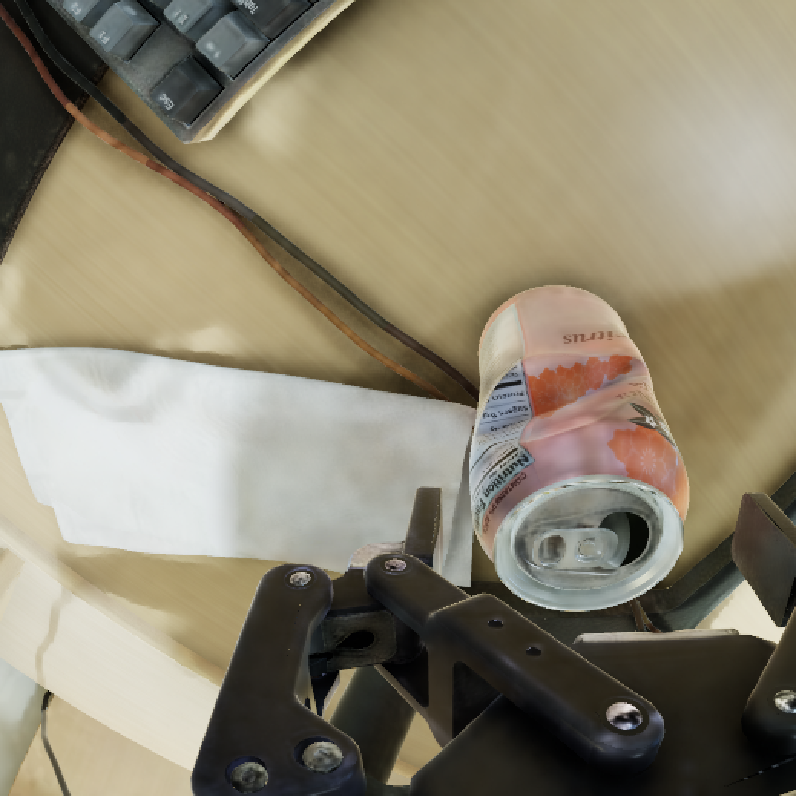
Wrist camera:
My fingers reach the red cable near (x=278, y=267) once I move 11.8 centimetres left, 6.2 centimetres up and 8.3 centimetres forward.
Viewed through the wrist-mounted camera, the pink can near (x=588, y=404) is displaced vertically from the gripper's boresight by 2.6 centimetres up.
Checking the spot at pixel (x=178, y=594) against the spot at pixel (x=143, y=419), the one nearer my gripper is the spot at pixel (x=143, y=419).
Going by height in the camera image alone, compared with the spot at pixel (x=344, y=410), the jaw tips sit lower.
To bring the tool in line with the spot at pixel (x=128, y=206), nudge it left.
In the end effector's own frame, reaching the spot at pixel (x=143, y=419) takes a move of 20.7 centimetres left, 1.2 centimetres down and 9.8 centimetres forward.
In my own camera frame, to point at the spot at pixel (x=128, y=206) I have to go up.
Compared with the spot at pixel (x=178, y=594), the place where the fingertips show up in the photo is higher.
